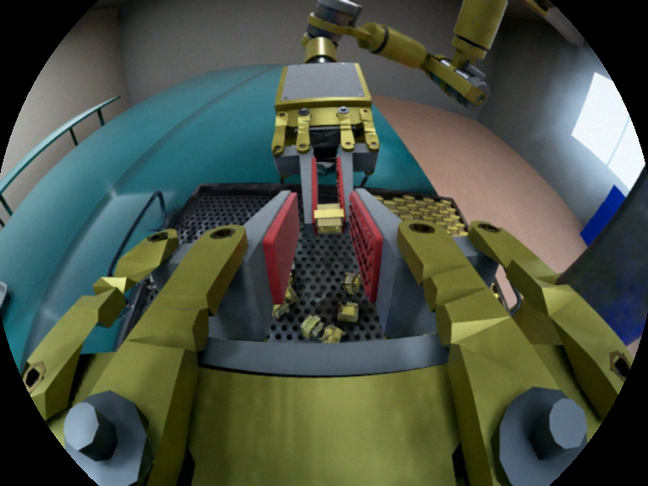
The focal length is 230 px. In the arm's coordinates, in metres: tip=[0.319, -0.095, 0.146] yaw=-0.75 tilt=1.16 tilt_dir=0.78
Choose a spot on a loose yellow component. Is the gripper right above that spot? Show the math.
Loose yellow component: pixel (324, 220)
Spot straight below the gripper: (313, 315)
Offset right in the image: about 0.002 m
Offset up in the image: about 0.017 m
Image right, in the arm's axes = (cos(yaw), sin(yaw)) = (cos(-0.75), sin(-0.75)) = (0.732, -0.682)
Image up, in the arm's axes = (-sin(yaw), cos(yaw)) = (0.682, 0.732)
Move = offset right * image right + offset up * image up = 0.002 * (0.732, -0.682) + 0.017 * (0.682, 0.732) = (0.013, 0.011) m
Target = tip + move = (0.319, -0.095) + (0.013, 0.011) = (0.332, -0.084) m
Distance to move = sqrt(0.013^2 + 0.011^2) = 0.017 m
Lined up (within 0.02 m)? 0.017 < 0.02, so yes
